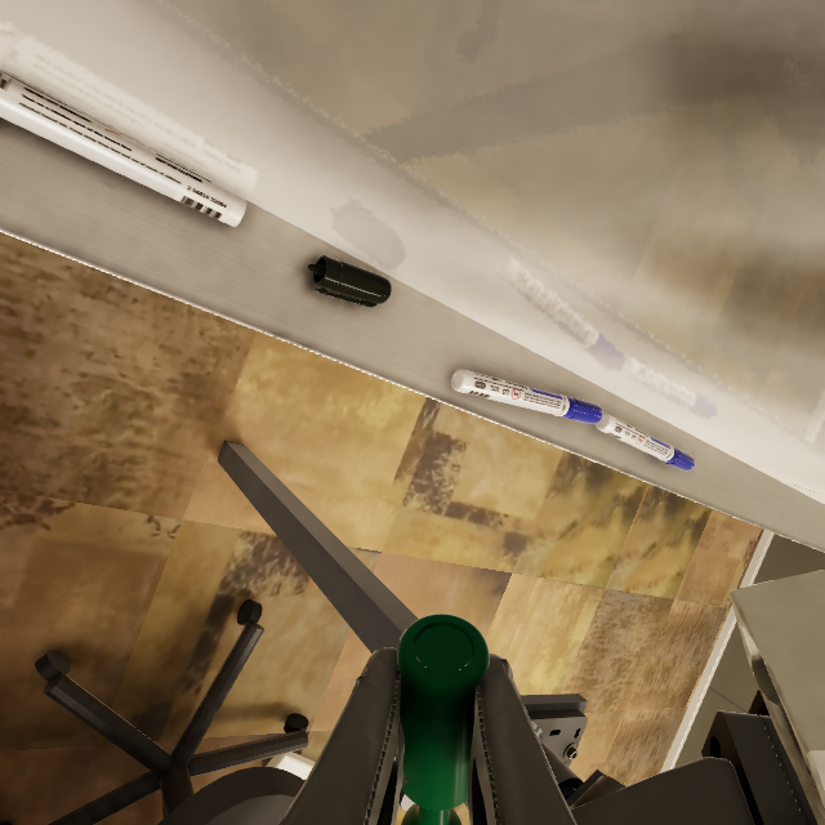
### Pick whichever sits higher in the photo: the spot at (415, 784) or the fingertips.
In the photo, the fingertips appear higher than the spot at (415, 784).

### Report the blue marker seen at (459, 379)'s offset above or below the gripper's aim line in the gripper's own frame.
You'd move 7.0 cm down.

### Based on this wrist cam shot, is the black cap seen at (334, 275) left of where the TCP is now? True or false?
True.

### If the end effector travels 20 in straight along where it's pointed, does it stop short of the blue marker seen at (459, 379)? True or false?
False.

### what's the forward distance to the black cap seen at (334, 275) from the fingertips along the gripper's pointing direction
21.8 cm ahead.

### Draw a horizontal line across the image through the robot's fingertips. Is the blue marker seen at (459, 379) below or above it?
In the image, the blue marker seen at (459, 379) is above the robot's fingertips.

